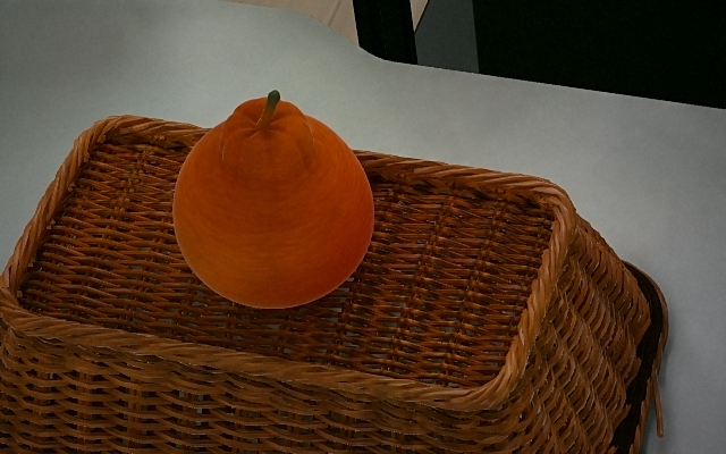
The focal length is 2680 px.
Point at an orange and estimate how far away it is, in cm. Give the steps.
Position in the image: (254, 227)
Edges: (200, 138), (343, 281)
Size in pixels = √((343 - 200)² + (281 - 138)²) = 202 px
Physical size ≈ 8.4 cm
Depth = focal length · physical size / size in pixels = 2680 · 8.4 / 202 = 111.4 cm
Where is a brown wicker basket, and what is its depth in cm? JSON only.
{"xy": [566, 296], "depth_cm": 115.1}
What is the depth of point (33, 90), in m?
1.365
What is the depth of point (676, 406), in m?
1.198
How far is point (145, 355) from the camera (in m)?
1.136
